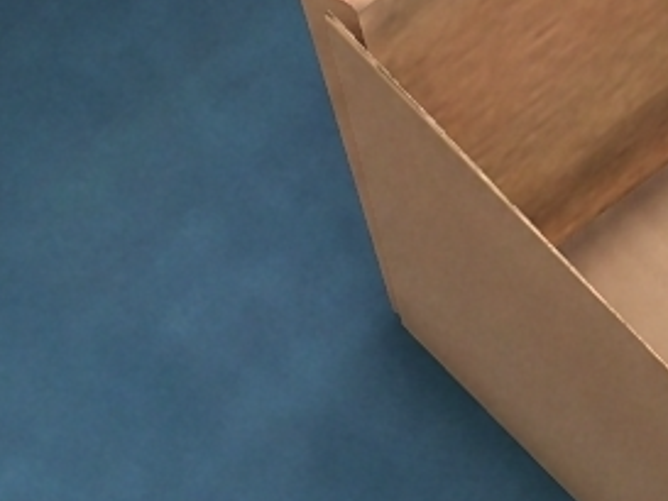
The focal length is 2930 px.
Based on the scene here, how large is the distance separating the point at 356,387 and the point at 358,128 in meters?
0.08

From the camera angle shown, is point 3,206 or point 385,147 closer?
point 385,147

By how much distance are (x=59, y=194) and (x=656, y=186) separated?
0.12m

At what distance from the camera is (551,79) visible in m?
0.52

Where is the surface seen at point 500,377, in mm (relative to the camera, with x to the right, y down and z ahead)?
(30, 23, 525)

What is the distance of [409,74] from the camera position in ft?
1.59

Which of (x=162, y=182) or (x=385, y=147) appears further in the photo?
(x=162, y=182)

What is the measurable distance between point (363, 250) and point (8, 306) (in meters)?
0.07

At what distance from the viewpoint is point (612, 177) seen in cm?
55.8

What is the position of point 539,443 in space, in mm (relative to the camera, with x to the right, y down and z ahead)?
(37, 35, 535)

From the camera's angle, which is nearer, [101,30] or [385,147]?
[385,147]

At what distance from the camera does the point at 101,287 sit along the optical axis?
57.1cm

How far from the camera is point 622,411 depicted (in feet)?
1.54

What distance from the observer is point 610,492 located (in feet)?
1.69

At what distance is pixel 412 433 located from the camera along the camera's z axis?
551mm

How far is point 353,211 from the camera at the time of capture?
1.883ft

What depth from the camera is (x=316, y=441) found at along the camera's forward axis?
0.55m

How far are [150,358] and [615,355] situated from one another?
0.14 meters

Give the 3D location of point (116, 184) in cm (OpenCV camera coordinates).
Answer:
(-4.3, -1.3, 58.1)

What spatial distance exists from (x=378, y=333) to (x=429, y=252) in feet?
0.19
